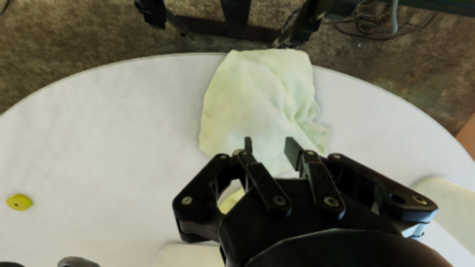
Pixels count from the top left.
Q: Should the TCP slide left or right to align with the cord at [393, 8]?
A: Going by the photo, right.
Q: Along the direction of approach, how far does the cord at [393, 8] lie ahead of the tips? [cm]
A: Estimated 3.3 cm.
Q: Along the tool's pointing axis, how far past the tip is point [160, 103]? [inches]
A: Around 2.4 in to go.
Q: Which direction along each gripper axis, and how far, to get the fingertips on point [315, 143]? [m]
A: Measured from the fingertips in the gripper's frame, point [315, 143] lies 0.088 m right, 0.027 m down and 0.057 m forward.
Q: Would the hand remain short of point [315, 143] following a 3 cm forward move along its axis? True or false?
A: true
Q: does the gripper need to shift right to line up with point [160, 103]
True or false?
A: false
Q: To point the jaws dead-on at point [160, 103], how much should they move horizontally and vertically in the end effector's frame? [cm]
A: The gripper should go 15.1 cm left and 3.5 cm up.
